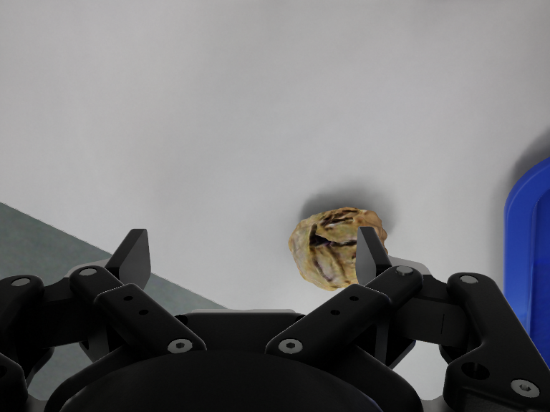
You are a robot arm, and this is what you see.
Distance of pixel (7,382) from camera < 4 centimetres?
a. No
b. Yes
a
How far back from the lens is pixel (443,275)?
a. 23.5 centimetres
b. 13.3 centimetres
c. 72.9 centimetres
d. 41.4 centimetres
d
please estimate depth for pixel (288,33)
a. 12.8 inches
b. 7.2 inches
a
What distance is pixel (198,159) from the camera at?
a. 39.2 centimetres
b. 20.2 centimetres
a
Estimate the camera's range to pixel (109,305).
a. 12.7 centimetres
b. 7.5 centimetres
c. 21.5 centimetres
a
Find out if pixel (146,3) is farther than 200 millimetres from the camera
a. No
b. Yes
b
